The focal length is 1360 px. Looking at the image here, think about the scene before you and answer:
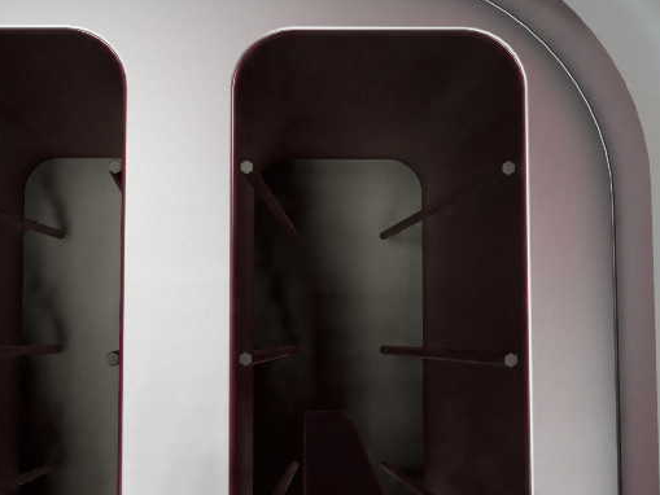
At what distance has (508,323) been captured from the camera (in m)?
0.154

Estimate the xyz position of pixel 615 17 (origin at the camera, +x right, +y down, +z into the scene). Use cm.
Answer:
(2.7, -2.2, 13.1)

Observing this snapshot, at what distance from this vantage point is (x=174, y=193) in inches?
5.58

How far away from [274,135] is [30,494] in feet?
0.267

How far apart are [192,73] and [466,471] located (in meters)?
0.076

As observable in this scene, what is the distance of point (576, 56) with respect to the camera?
0.457 ft

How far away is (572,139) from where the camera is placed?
14.3 centimetres

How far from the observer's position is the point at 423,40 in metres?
0.149

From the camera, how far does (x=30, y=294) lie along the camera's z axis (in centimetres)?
24.6

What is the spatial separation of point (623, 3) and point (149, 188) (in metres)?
0.051

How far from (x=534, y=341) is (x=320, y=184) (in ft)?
0.367

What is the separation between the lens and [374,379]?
24.8 centimetres

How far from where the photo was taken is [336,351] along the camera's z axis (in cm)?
24.8

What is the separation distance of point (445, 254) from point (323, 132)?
0.090 ft

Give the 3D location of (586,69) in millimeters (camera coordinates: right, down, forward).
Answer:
(26, -18, 139)

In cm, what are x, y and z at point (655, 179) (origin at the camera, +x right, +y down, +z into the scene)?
(3.1, -0.6, 13.0)

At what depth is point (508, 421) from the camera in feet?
0.506
